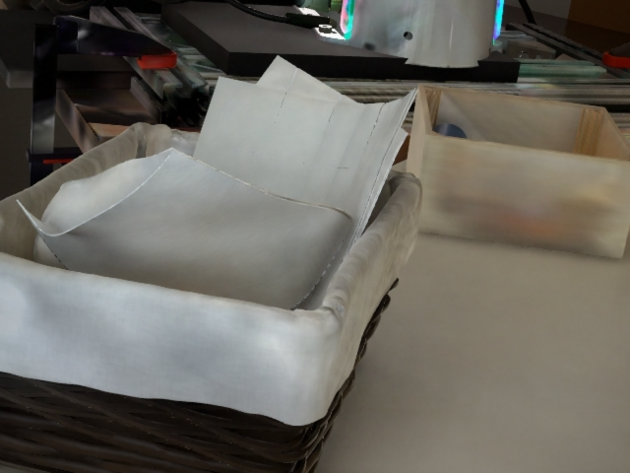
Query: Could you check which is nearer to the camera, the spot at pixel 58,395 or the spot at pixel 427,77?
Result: spot at pixel 58,395
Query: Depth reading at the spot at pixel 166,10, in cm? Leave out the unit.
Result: 113.0
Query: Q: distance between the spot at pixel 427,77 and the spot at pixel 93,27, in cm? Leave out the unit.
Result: 29.2
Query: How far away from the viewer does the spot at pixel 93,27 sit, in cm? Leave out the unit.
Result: 94.7
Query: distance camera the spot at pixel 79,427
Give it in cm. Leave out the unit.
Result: 43.0
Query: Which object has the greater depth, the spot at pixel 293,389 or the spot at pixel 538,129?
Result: spot at pixel 538,129
